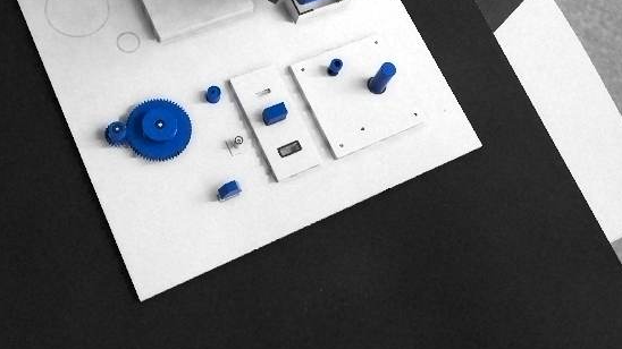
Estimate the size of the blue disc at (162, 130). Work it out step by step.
True size ~ 5.8 cm
Opposite edges: (129, 130), (191, 130)
Size in pixels = 191 - 129 = 62 px
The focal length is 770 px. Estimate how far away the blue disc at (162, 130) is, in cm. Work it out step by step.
Distance = focal length * true size / size in pixels = 770 * 5.8 / 62 = 72.0 cm
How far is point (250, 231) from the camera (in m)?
0.729
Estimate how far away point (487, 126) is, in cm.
84.0
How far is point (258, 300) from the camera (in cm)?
71.2
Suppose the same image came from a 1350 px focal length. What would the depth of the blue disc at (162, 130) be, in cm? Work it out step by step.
Distance = focal length * true size / size in pixels = 1350 * 5.8 / 62 = 126.3 cm
